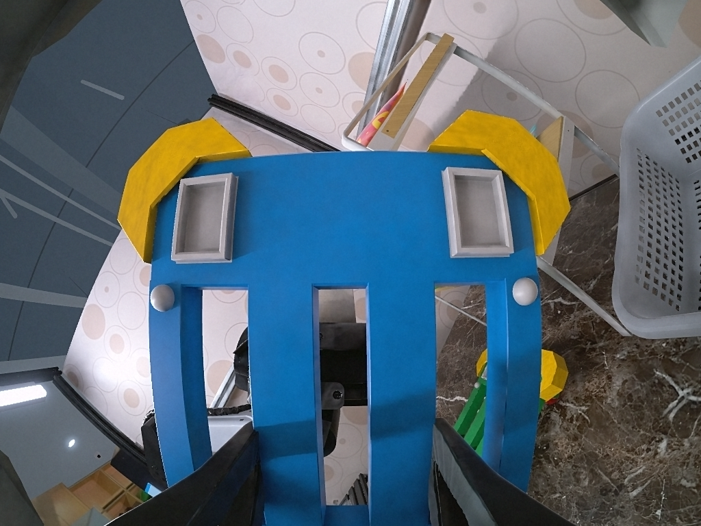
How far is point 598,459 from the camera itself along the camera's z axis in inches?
7.05

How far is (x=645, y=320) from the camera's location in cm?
13.7

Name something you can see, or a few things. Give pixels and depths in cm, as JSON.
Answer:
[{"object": "blue dolly", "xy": [211, 197], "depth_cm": 9.2}, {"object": "light grey plastic basket", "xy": [649, 308], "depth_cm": 16.2}]

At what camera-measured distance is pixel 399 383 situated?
0.08m

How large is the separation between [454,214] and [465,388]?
518mm

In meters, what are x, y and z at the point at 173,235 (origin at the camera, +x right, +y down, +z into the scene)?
(-0.057, -0.009, 0.086)

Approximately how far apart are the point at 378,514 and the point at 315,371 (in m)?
0.06

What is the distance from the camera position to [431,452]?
0.08 meters

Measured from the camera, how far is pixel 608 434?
0.19 m

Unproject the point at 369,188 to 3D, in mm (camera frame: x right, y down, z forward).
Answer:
(6, -23, 92)

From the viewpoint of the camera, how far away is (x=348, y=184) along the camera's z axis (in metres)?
0.09

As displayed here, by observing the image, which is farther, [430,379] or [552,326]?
[552,326]

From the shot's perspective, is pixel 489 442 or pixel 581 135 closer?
pixel 489 442

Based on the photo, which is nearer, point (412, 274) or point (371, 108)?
point (412, 274)

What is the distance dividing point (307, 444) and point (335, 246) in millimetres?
61

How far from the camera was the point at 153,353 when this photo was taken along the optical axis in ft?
0.28

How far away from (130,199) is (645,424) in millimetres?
392

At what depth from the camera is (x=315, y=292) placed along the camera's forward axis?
0.312 ft
